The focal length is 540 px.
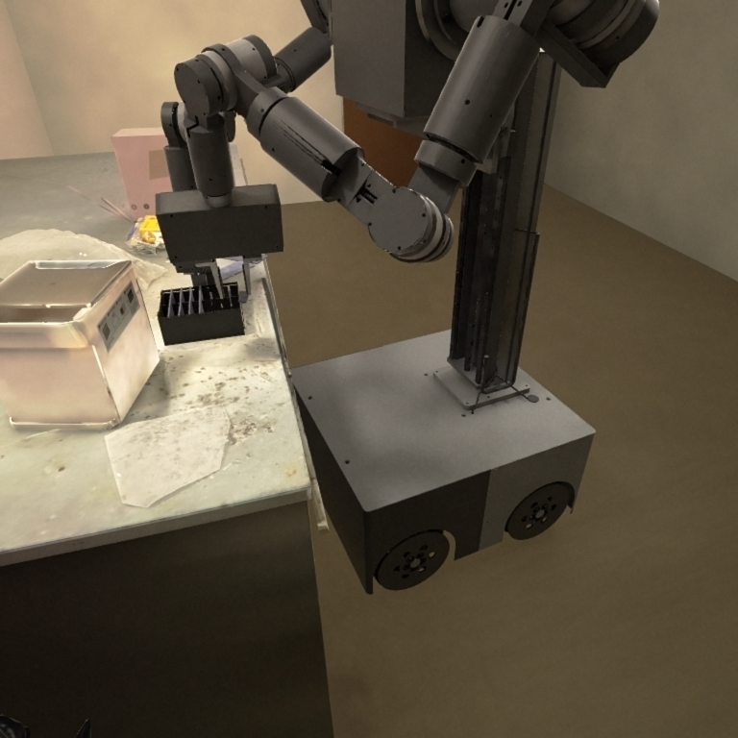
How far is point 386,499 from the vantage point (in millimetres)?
1072

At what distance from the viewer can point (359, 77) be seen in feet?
2.992

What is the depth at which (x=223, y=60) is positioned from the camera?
0.581 meters

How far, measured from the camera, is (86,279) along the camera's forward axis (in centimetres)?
71.3

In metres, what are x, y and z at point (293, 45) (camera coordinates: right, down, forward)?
(-0.153, -0.655, 1.103)

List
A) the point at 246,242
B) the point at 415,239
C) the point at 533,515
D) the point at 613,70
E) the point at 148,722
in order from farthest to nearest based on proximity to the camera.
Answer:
the point at 533,515 > the point at 148,722 > the point at 246,242 > the point at 613,70 > the point at 415,239

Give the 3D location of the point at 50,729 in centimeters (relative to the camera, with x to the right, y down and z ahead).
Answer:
(-45.7, 51.8, 78.1)

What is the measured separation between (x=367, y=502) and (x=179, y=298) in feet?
1.706

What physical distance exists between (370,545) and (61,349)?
0.693 metres

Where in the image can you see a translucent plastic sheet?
(170, 442)

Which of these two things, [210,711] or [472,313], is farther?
[472,313]

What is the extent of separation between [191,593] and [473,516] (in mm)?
681

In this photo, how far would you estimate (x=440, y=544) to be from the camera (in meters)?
1.211

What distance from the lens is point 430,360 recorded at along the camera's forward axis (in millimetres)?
1482

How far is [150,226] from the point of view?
1.261 m

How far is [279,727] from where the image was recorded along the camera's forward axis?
3.086 ft

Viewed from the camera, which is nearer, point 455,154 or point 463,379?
point 455,154

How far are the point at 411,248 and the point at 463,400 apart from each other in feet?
2.640
